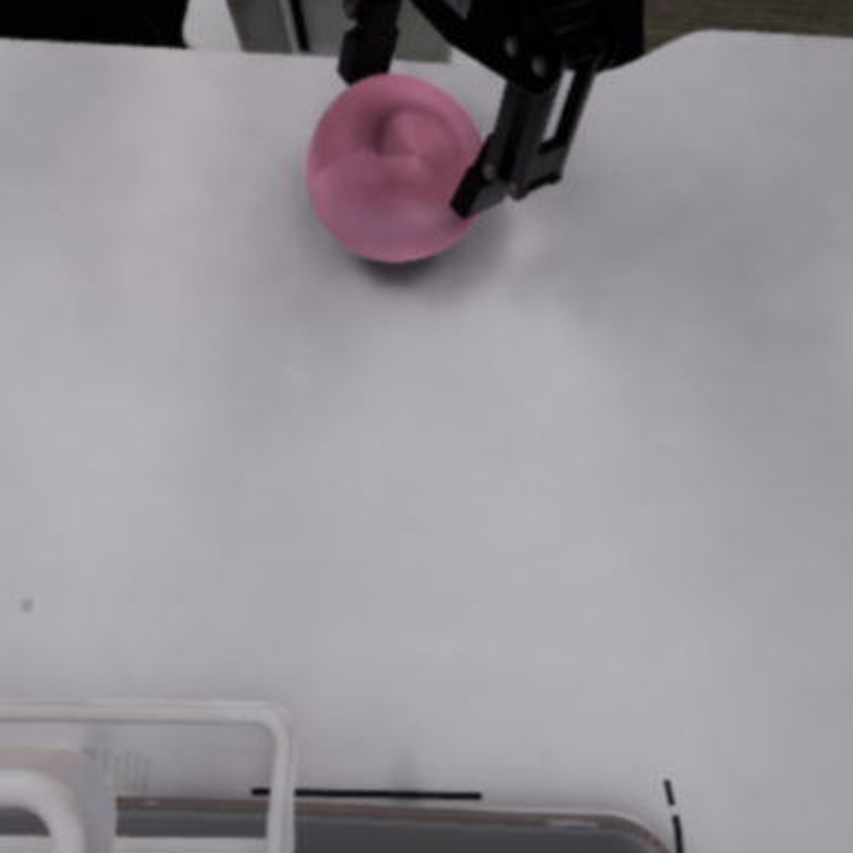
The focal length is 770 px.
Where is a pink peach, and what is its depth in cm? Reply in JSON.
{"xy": [386, 185], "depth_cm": 25.4}
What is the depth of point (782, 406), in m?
0.285
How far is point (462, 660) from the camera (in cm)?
25.2
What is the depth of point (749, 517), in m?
0.271
